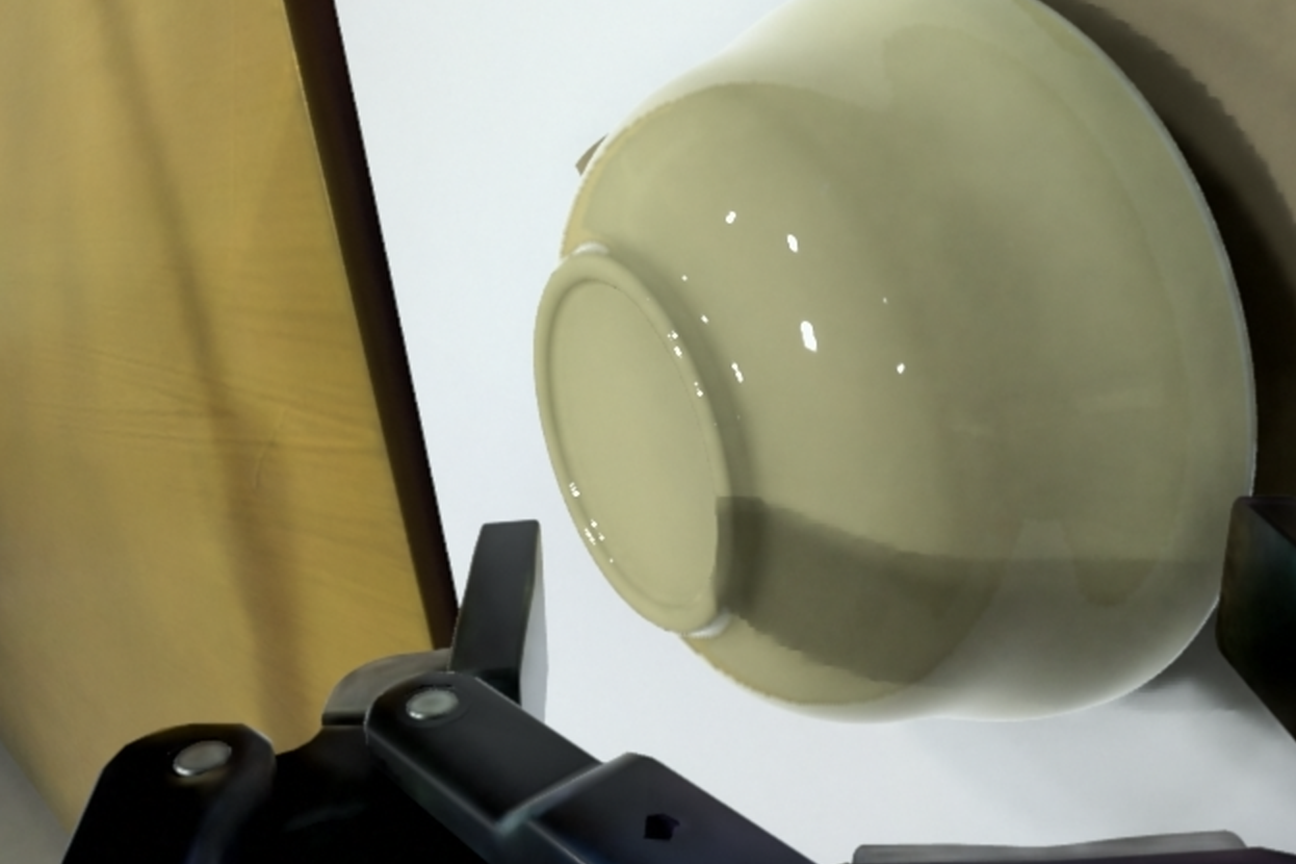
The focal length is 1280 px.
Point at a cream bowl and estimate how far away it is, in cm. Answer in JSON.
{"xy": [879, 410], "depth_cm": 16.1}
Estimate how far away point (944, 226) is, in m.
0.163
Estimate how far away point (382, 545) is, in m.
0.486
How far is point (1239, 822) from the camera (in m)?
0.218
